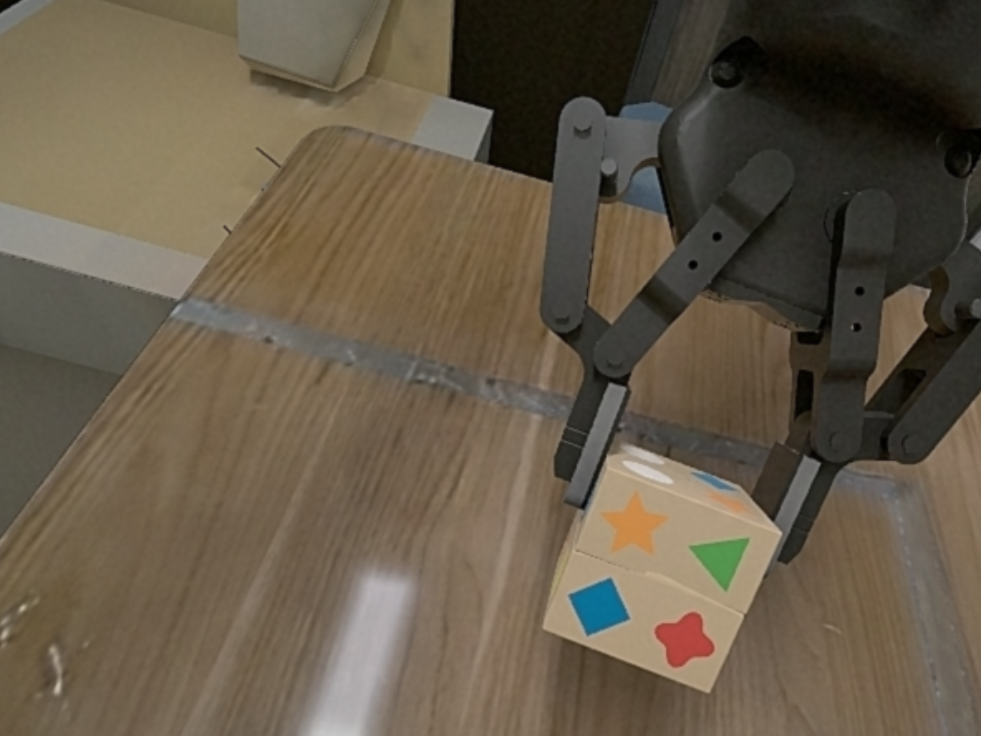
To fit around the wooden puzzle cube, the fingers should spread 52 mm.
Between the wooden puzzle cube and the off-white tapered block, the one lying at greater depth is the off-white tapered block.
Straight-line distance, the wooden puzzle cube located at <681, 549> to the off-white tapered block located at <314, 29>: 1542 mm.
